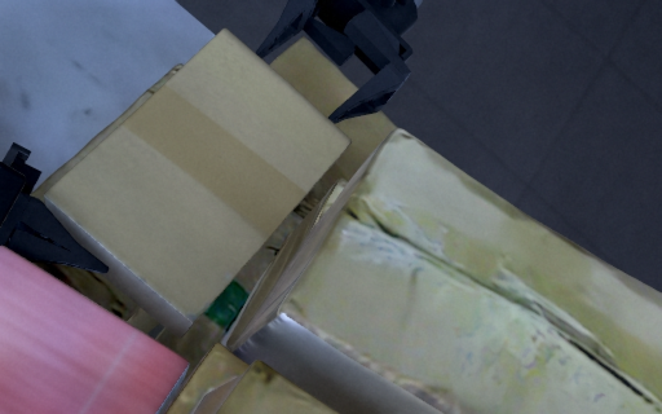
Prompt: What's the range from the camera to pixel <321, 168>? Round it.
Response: 0.55 m

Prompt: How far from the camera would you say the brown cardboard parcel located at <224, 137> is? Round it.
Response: 0.53 m

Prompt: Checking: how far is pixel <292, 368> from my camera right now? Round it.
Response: 0.41 m

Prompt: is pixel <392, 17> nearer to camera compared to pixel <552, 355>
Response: no

